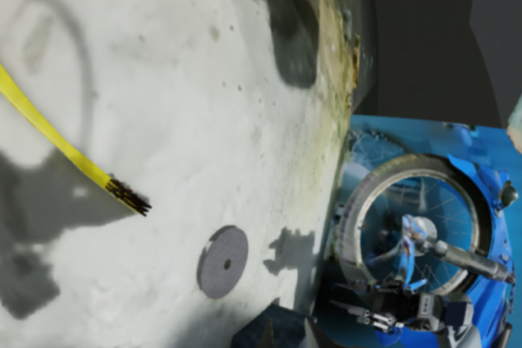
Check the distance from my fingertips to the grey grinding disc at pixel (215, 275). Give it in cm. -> 20.2 cm
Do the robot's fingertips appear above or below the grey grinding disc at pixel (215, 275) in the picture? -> below
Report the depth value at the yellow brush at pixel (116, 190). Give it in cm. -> 15.1 cm
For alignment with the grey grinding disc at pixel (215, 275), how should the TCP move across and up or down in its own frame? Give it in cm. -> left by 7.1 cm, down by 7.0 cm
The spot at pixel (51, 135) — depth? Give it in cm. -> 11.3 cm
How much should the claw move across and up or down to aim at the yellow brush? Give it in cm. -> left by 11.7 cm, up by 5.7 cm
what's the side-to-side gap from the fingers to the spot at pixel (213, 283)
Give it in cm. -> left by 7.3 cm
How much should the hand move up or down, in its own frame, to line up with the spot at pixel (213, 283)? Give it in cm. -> down by 8.1 cm
